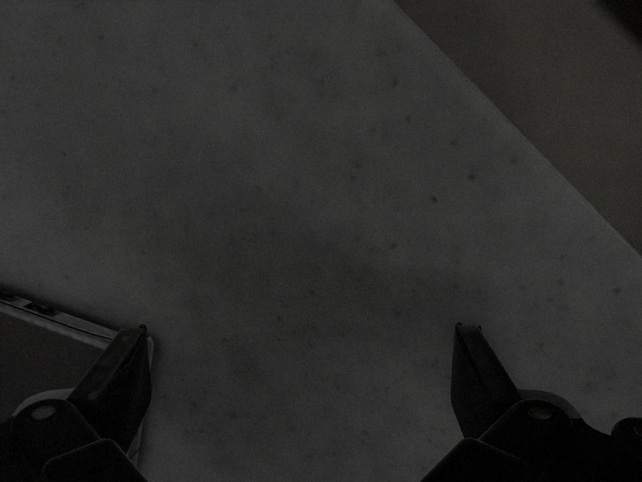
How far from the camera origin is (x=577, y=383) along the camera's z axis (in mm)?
194

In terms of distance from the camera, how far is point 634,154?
0.319 metres

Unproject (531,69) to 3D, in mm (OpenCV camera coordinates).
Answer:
(116, -94, 324)

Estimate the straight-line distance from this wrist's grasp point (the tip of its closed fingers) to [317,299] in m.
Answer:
0.039

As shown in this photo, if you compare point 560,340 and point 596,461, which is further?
point 560,340

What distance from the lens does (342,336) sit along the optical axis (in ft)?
0.703

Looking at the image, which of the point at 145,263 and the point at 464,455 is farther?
the point at 145,263

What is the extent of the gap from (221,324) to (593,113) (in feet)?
0.762

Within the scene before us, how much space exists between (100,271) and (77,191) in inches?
1.30

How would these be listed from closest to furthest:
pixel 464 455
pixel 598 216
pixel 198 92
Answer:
pixel 464 455, pixel 598 216, pixel 198 92

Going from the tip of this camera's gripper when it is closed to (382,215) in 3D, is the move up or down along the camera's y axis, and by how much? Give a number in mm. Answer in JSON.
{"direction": "up", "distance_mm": 38}

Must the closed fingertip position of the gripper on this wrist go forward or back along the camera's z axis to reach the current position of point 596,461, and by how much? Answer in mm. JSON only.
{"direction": "back", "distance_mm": 65}

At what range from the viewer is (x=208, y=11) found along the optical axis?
20.2 centimetres

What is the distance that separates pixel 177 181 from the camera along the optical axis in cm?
22.0

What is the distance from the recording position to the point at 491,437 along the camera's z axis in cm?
10.9

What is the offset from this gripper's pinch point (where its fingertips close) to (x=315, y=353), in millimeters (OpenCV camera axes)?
(3, 12, 43)

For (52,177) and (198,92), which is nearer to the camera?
(198,92)

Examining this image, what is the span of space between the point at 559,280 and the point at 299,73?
0.358 feet

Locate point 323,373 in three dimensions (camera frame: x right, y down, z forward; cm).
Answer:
(0.1, 5.0, 22.0)

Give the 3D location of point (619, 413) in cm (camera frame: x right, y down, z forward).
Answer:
(9.8, 5.7, 19.2)

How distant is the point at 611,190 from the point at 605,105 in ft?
0.152

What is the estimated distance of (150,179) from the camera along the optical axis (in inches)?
8.77

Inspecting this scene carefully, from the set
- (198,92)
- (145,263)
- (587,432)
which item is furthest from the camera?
(145,263)

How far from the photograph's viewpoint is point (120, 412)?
0.135 meters

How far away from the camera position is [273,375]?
8.89 inches

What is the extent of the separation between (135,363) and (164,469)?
0.414 ft

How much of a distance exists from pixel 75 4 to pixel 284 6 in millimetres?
81
